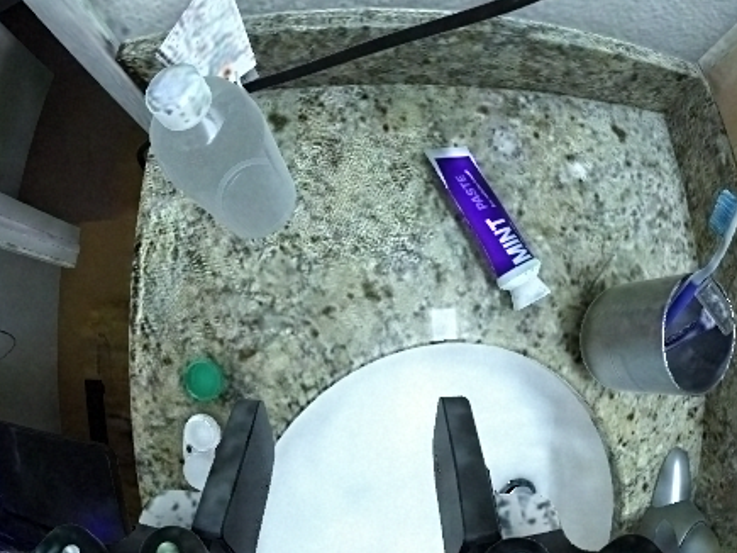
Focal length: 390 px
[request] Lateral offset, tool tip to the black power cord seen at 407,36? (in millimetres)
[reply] right 23
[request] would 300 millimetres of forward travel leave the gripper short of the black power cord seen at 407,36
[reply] No
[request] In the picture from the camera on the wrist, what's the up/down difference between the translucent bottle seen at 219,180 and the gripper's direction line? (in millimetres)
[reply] up 34
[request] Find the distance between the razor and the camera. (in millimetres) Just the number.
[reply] 178
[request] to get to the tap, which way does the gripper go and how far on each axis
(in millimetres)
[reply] right 272, down 231, forward 29
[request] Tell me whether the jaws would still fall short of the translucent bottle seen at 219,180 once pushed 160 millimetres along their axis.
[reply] No
